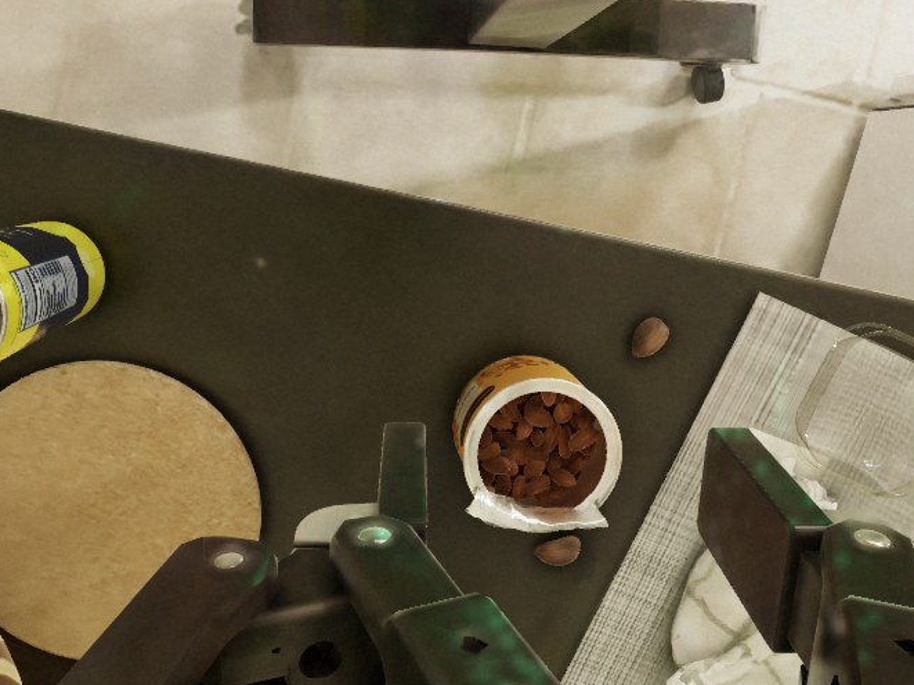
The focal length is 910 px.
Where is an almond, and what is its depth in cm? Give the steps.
Pixel: (647, 341)
Edges: (632, 354), (663, 322)
Size in pixels = √((663 − 632)² + (354 − 322)²) = 45 px
Actual size ≈ 2.6 cm
Depth = focal length × actual size / size in pixels = 910 × 2.6 / 45 = 52.6 cm
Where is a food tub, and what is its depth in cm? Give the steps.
Pixel: (498, 378)
Edges: (537, 357), (537, 532)
Size in pixels = 532 − 357 = 175 px
Actual size ≈ 9.9 cm
Depth = focal length × actual size / size in pixels = 910 × 9.9 / 175 = 51.5 cm
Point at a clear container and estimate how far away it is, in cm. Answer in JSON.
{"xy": [895, 418], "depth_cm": 55.4}
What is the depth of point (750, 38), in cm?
111.5
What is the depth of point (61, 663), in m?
0.553
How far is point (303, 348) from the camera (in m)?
0.528
